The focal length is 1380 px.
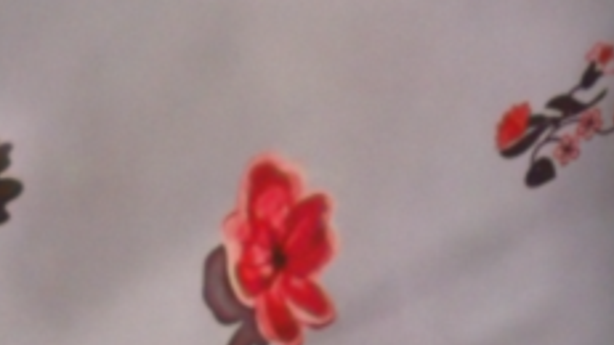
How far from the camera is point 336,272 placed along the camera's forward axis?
78.3cm

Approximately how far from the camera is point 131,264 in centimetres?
70.9

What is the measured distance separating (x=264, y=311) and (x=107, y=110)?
0.158 meters

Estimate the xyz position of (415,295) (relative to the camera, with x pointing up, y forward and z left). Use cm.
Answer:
(-7.4, 82.2, -6.5)

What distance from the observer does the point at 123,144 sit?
27.04 inches

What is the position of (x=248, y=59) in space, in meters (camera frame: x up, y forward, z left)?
(0.058, 0.711, 0.030)

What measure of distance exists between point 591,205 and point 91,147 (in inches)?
13.93

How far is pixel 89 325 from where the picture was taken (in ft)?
2.316

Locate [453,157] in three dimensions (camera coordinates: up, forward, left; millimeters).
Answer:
(8, 806, -86)

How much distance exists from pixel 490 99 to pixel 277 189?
0.148 meters

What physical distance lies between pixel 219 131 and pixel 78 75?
0.086m

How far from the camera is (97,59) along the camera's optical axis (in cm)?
66.6

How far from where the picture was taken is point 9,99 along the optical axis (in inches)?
25.49

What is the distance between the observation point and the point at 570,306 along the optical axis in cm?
89.8

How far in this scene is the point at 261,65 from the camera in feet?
2.351

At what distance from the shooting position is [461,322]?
848mm
